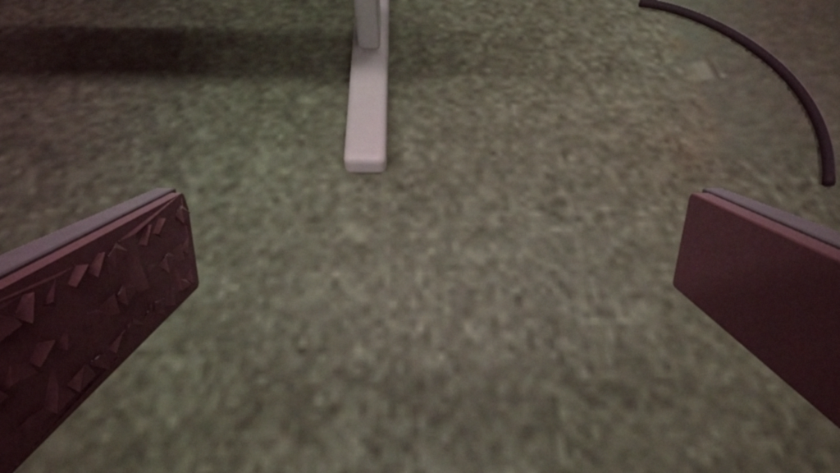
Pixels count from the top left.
* **gripper translation to point (490,376):** Right by 0.07 metres, then down by 0.25 metres, then forward by 0.31 metres.
* **gripper advance to level with point (391,469):** 0.24 metres.
* **fingertip distance (point (247,429)):** 0.42 metres.
* **point (391,469) lateral position vs fingertips:** Left by 0.03 metres.
